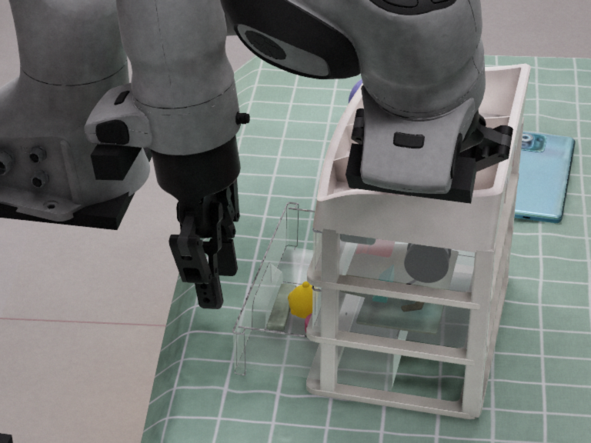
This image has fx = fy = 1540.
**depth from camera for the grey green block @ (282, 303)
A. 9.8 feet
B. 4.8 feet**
B.

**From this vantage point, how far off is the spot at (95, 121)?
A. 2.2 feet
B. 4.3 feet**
B.

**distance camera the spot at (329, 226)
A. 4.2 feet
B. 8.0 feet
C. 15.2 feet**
A.

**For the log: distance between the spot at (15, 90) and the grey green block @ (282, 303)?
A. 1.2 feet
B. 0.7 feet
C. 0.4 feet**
A.

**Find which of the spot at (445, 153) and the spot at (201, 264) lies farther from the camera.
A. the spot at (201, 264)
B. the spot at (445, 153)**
A.

